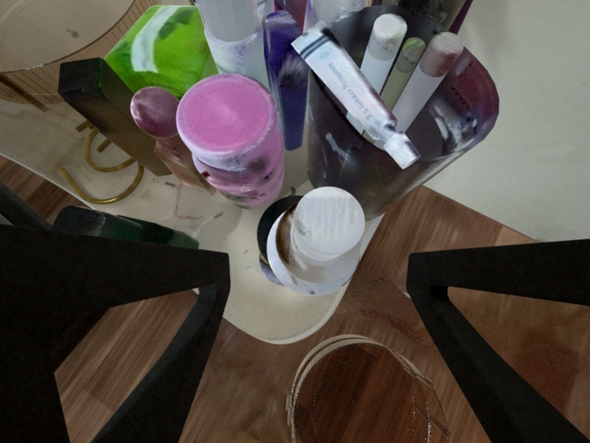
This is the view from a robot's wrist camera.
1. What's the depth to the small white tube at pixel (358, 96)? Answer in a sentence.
The estimated depth of the small white tube at pixel (358, 96) from the camera is 4.6 inches.
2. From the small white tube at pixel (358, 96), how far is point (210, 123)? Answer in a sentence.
The straight-line distance between the small white tube at pixel (358, 96) and point (210, 123) is 3.5 inches.
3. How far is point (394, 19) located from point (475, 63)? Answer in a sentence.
Point (394, 19) and point (475, 63) sit about 2.1 inches from each other.
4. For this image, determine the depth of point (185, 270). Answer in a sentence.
Seen from the camera, point (185, 270) lies at a depth of 2.1 inches.
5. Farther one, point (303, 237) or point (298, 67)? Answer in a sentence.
Of point (303, 237) and point (298, 67), the one farther from the camera is point (298, 67).
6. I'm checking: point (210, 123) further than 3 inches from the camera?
yes
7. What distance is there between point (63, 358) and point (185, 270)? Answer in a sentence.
The real-world distance between point (63, 358) and point (185, 270) is approximately 21.9 inches.
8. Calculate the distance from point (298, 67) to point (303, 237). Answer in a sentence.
Point (303, 237) lies at a distance from point (298, 67) of about 6.3 inches.
